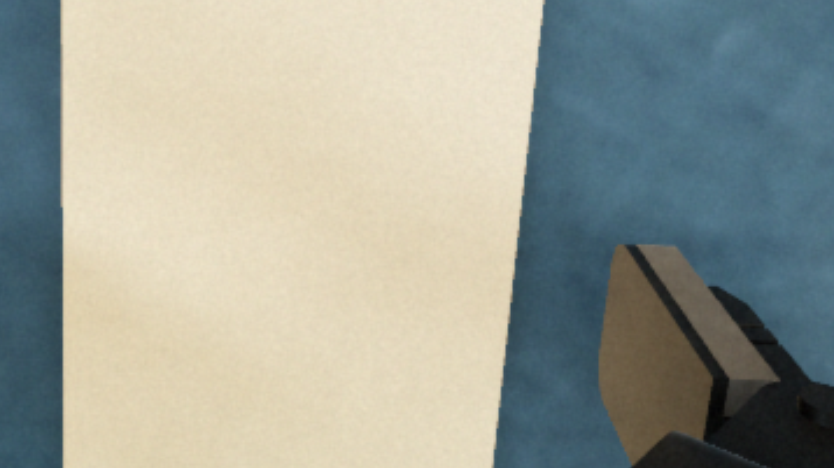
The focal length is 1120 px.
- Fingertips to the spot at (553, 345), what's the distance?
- 5.2 centimetres
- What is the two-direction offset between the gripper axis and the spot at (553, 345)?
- right 4.2 centimetres, down 2.2 centimetres
